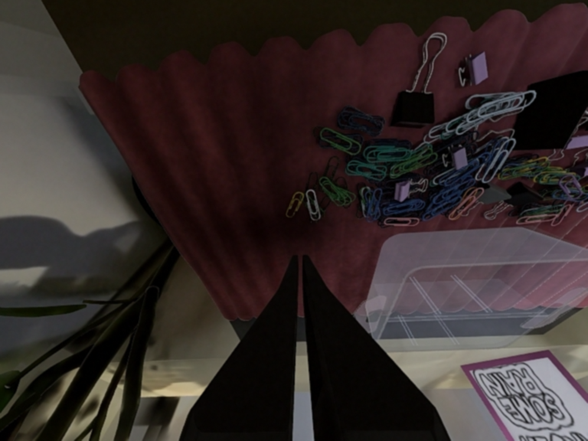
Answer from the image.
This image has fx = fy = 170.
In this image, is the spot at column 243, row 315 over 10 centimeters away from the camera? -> yep
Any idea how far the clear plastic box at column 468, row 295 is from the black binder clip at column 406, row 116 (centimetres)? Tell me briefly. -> roughly 18.9 centimeters
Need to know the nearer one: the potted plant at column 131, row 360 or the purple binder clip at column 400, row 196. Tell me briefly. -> Closer: the purple binder clip
